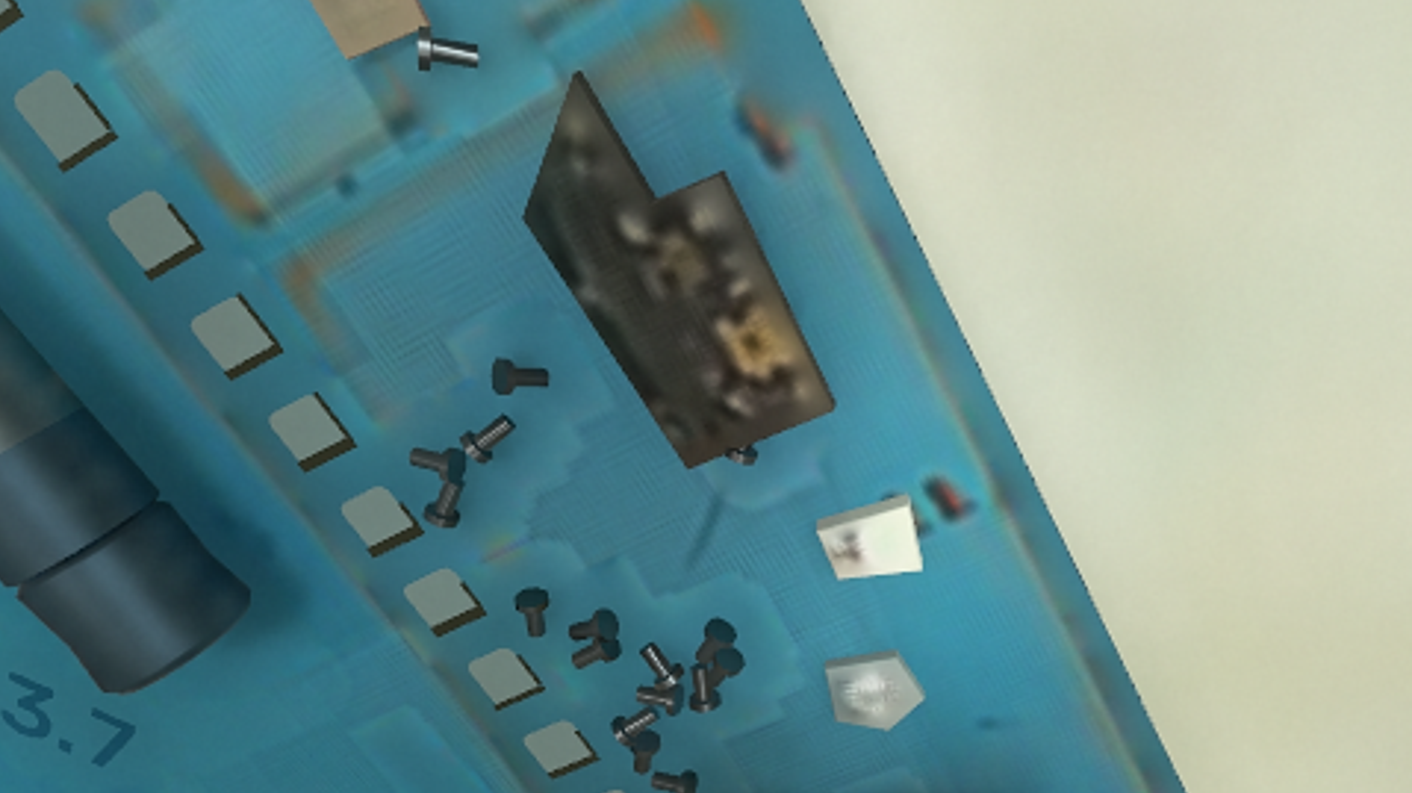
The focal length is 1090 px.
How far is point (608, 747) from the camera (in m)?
0.10
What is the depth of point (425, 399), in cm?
8.3
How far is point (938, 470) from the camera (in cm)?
8.5
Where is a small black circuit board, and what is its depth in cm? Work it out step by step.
Position in the image: (667, 263)
Opposite edges: (563, 103), (779, 432)
Span in the image = sqrt((779 - 563)**2 + (432 - 103)**2) = 394 px
Real span ~ 2.7 cm
Depth = focal length * real span / span in the image = 1090 * 2.7 / 394 = 7.5 cm
